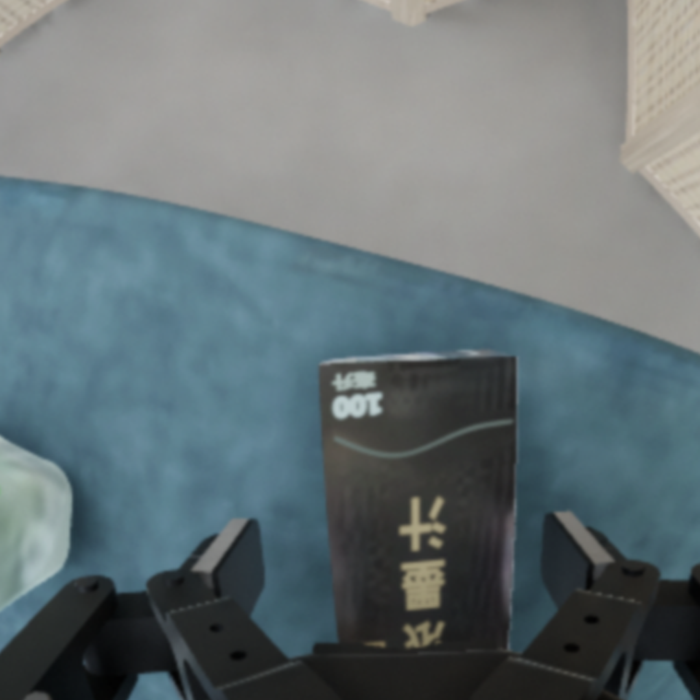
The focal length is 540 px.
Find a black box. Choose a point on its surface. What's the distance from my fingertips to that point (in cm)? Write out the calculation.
Where the fingertips would meet: at (402, 544), depth ≈ 15.0 cm
Black box: at (434, 580), depth ≈ 13.4 cm
Ahead = object depth - fingertip depth = 13.4 - 15.0 = -1.6 cm
Right of the fingertips ≈ 0.9 cm
Down from the fingertips ≈ 0.5 cm
Distance = sqrt(ahead^2 + right^2 + down^2) = sqrt((-1.6)^2 + 0.9^2 + 0.5^2) = 1.9 cm
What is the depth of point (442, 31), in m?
0.825
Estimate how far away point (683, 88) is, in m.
0.621
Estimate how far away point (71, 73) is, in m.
0.801
